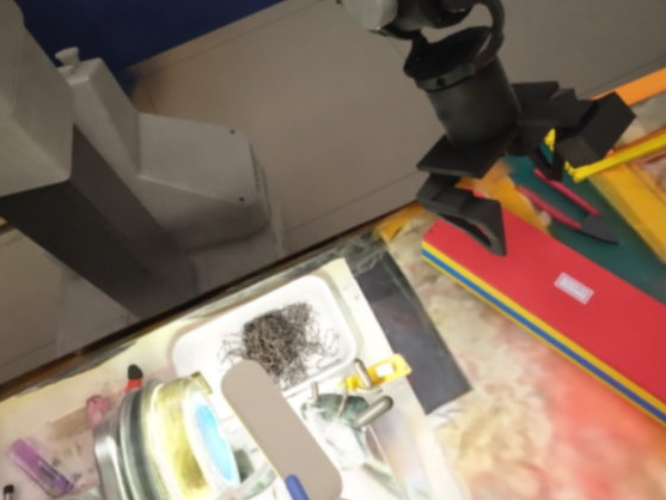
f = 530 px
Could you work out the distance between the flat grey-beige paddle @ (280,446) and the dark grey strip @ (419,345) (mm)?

Best guess: 271 mm.

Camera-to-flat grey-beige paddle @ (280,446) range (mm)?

That's 287 mm.

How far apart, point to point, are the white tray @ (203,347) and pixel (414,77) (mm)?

347 mm

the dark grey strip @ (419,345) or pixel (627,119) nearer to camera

Pixel (627,119) is closest.

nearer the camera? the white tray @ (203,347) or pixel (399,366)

pixel (399,366)

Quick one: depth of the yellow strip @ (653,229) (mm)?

Around 549 mm.

